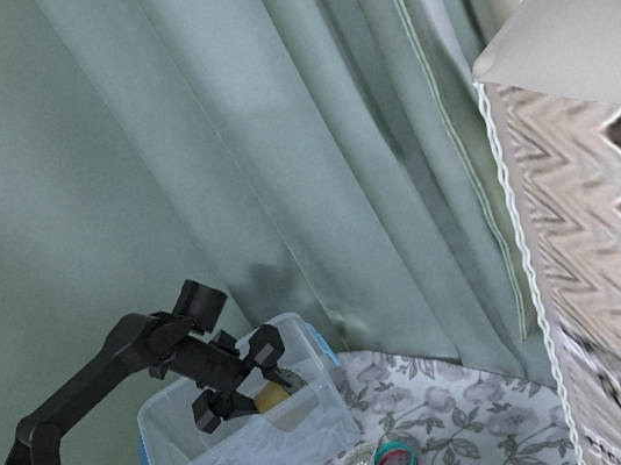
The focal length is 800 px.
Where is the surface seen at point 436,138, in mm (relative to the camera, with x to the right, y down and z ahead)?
(135, -99, 860)

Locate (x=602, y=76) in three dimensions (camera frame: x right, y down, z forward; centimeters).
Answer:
(19.5, -10.4, 53.4)

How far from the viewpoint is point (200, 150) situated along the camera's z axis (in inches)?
46.93

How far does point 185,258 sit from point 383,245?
1.368ft

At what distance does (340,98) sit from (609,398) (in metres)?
0.43

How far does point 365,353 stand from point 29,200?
589 millimetres

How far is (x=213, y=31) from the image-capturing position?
3.262ft

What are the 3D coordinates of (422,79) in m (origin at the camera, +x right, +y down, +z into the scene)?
(0.114, -0.152, 0.818)

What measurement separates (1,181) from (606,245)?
893mm

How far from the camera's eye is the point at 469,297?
108.2cm

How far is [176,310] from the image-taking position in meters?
1.14

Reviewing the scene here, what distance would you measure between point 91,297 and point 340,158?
486 mm

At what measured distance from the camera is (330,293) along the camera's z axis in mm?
1295

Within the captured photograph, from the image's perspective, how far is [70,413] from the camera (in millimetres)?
1014

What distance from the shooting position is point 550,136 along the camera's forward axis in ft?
1.98

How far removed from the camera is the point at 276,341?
3.804 ft

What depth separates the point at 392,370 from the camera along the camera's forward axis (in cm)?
133.2
